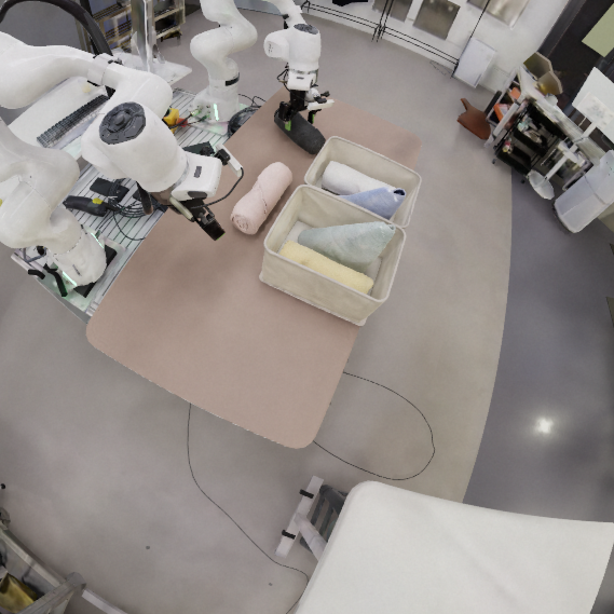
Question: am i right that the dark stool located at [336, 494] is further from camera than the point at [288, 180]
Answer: yes

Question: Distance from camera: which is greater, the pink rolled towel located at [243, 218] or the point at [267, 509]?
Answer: From the camera's viewpoint, the farther of the pink rolled towel located at [243, 218] and the point at [267, 509] is the point at [267, 509].

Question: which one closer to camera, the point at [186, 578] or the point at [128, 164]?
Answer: Of the point at [186, 578] and the point at [128, 164], the shallower in depth is the point at [128, 164].

